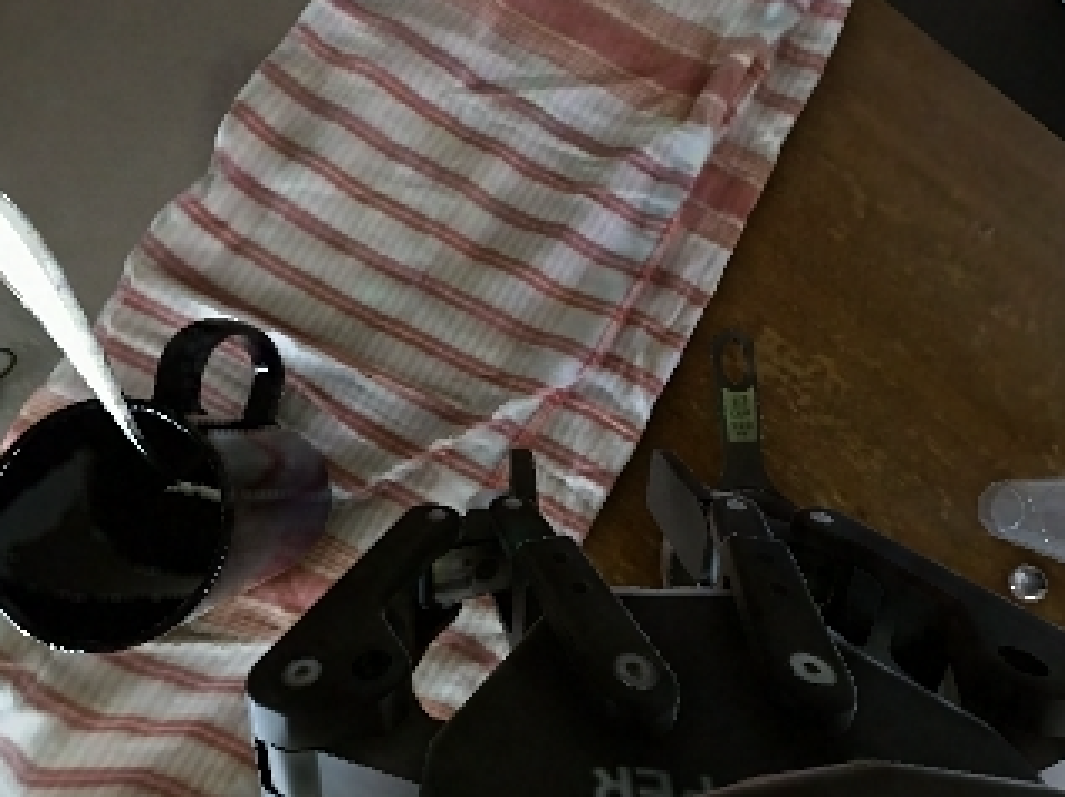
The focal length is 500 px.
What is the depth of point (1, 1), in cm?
106.0
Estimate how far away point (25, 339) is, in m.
1.032
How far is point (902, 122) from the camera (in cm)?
30.1
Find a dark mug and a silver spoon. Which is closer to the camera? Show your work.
Dark mug: at (78, 510), depth ~ 19.7 cm
Silver spoon: at (48, 286), depth ~ 13.1 cm
Comparison: 13.1 < 19.7
Answer: silver spoon
